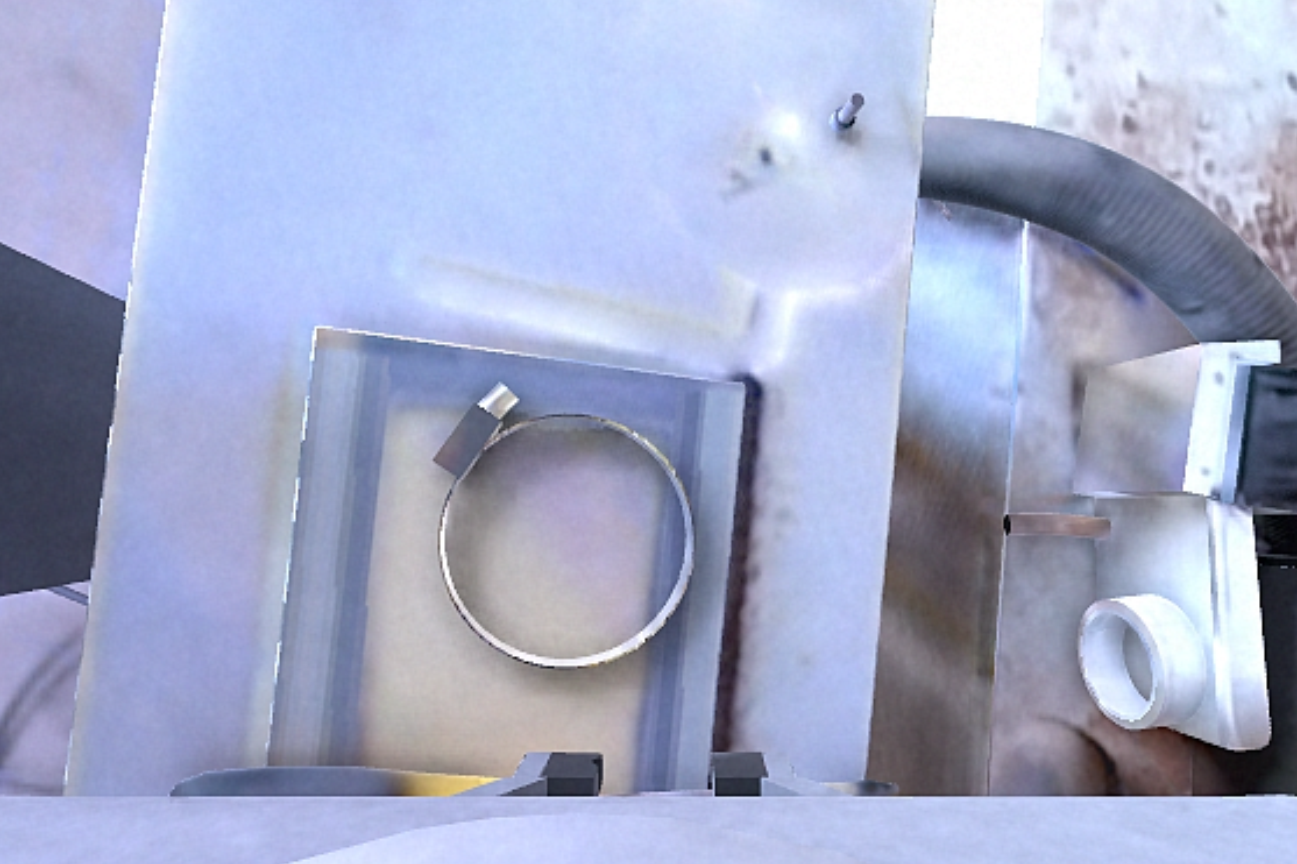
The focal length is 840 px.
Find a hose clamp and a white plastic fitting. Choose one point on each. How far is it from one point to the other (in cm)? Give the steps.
Hose clamp: pixel (469, 429), depth ≈ 25.4 cm
White plastic fitting: pixel (1258, 427), depth ≈ 43.1 cm
Offset across the image ≈ 36.2 cm
Depth offset = 43.1 - 25.4 = 17.7 cm
Distance = √(offset across the image² + depth offset²) = √(36.2² + 17.7²) = 40.3 cm
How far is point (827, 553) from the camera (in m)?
0.296
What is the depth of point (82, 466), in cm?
39.5
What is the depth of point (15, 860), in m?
0.094
